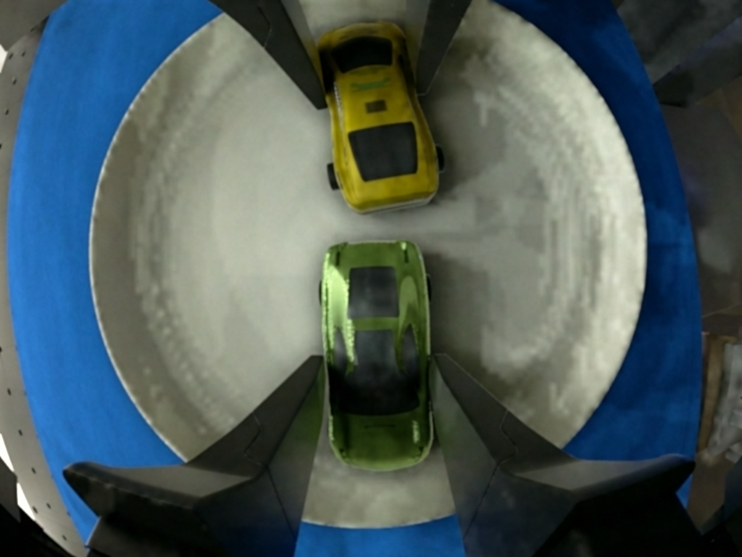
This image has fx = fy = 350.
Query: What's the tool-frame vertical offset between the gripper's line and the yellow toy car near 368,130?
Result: The up/down offset of the yellow toy car near 368,130 from the tool axis, in the gripper's own frame, is 71 mm up.
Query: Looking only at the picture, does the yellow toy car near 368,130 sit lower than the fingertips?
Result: No.
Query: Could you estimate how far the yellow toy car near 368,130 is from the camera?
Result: The camera's distance to the yellow toy car near 368,130 comes out to 98 mm.
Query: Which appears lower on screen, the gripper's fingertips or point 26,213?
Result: The gripper's fingertips are lower in the photo.
